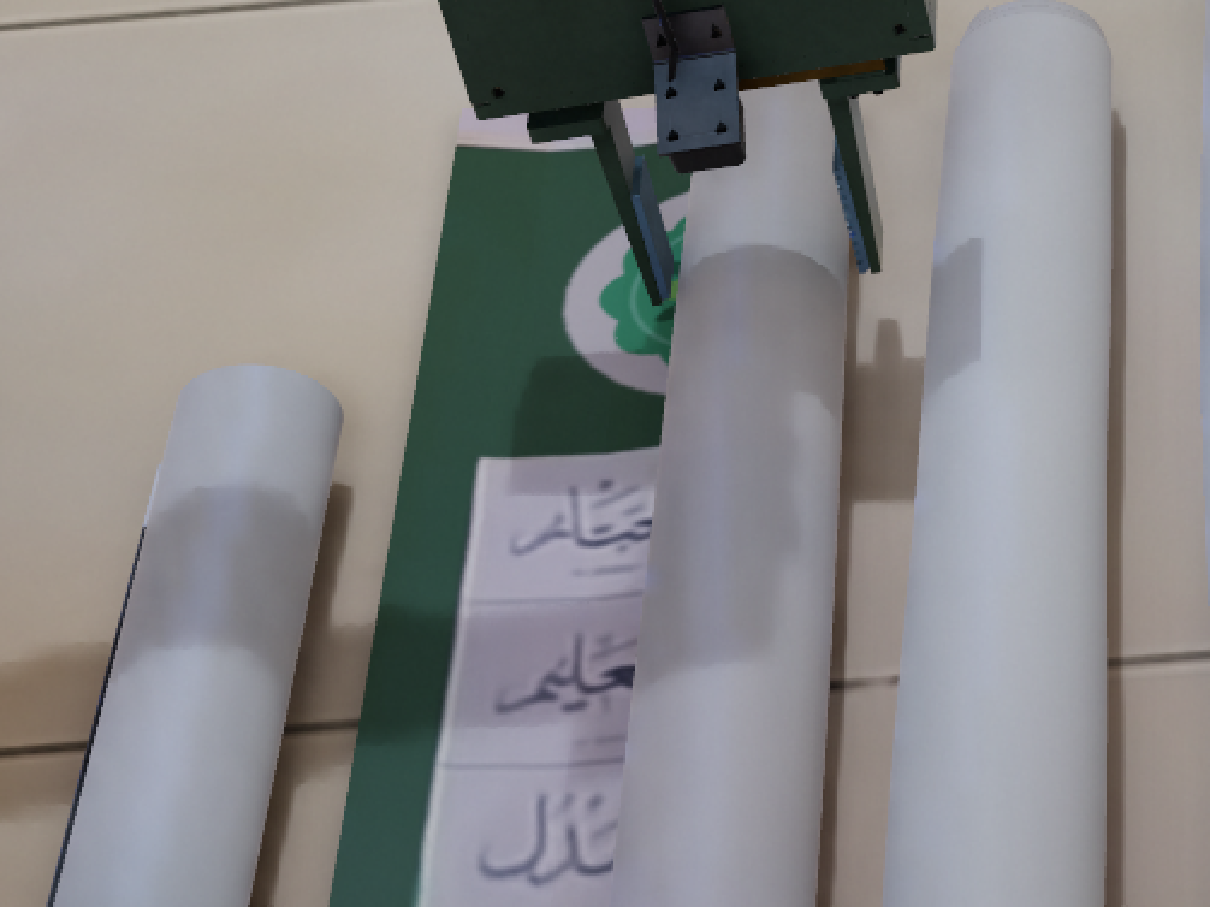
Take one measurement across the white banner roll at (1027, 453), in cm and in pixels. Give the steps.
Actual size ≈ 6.0 cm
Endpoints: (919, 453), (1106, 454)
Apparent size = sqrt((1106 - 919)^2 + (454 - 453)^2) = 187 px
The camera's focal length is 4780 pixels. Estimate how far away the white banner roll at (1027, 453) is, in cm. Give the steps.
Distance from the camera = focal length * actual size / apparent size = 4780 * 6.0 / 187 = 153.4 cm
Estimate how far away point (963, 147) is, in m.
1.651
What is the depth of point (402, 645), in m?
1.525
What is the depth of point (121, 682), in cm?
147.1
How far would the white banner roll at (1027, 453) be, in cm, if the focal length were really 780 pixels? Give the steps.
Distance from the camera = focal length * actual size / apparent size = 780 * 6.0 / 187 = 25.0 cm
